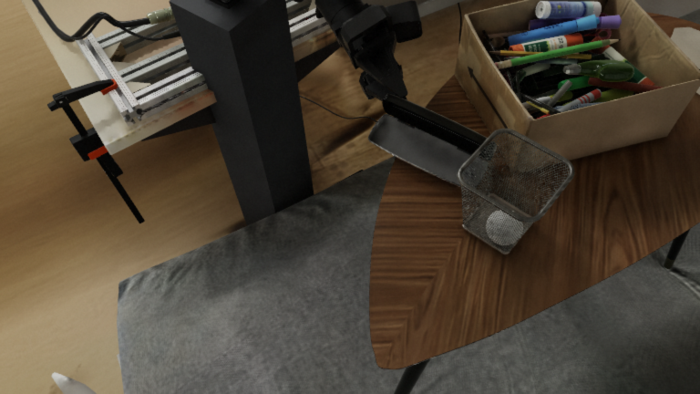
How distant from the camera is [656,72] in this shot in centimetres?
74.7

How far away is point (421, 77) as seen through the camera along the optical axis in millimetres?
2198

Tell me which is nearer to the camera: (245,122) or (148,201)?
(245,122)

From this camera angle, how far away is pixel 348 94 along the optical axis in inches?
85.30

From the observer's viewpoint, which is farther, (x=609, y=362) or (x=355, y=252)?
(x=355, y=252)

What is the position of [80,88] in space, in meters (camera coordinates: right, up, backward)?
(-0.498, 0.201, -1.046)

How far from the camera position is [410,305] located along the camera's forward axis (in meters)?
0.642

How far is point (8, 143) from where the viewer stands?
6.971ft

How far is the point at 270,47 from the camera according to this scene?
3.394 ft

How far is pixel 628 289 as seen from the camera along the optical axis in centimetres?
114.0

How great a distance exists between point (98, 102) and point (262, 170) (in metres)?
0.351

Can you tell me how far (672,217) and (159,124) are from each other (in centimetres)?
87.4

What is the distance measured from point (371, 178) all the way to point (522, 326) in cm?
49.1

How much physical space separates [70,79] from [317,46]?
51.2 centimetres

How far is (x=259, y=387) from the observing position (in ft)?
3.465

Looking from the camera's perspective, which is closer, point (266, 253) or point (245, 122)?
point (245, 122)

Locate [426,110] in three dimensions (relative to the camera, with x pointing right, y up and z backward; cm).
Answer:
(9.5, 10.8, -70.6)

